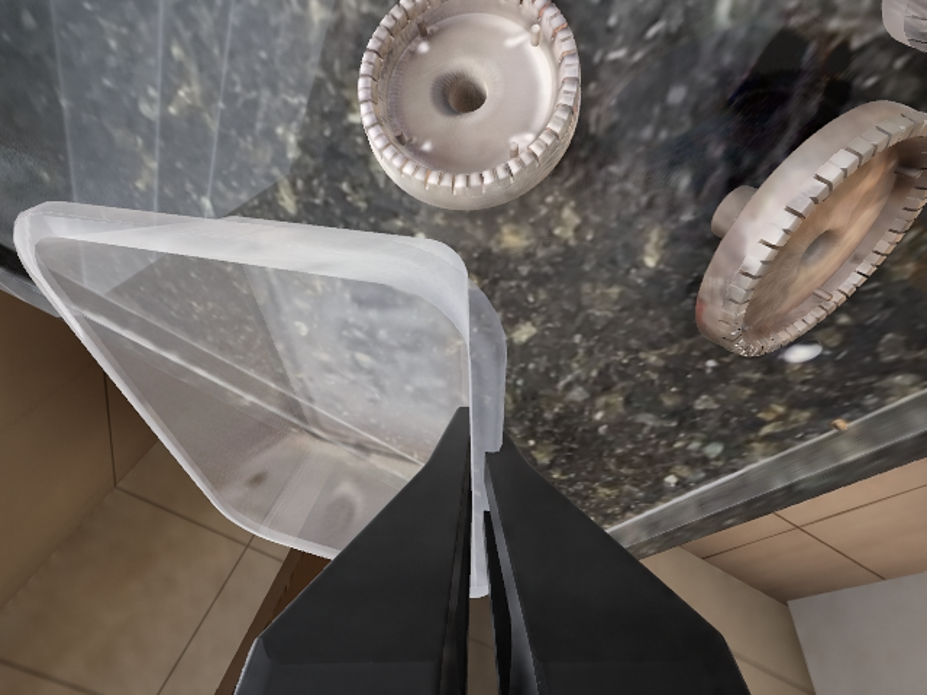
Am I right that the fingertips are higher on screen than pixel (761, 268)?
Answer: No.
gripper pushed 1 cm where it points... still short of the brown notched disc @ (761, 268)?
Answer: Yes.
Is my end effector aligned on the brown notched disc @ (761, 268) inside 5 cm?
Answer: No.
